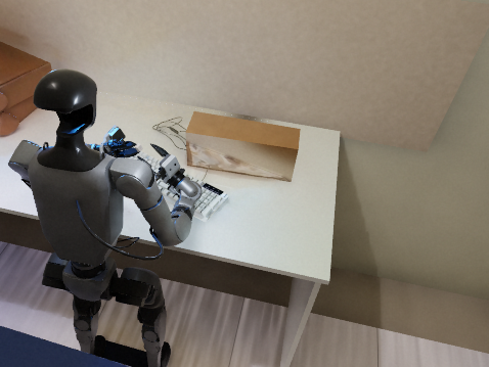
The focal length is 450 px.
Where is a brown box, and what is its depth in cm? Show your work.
Location: (212, 147)
Endpoints: (186, 137), (296, 155)
Span in the image = √((296 - 186)² + (155 - 137)²) = 111 px
Real span ≈ 35.2 cm
Distance = focal length · real span / span in the image = 450 · 35.2 / 111 = 142.7 cm
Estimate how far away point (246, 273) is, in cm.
222.7
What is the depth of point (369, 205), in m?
1.943
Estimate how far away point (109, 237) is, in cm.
112.2
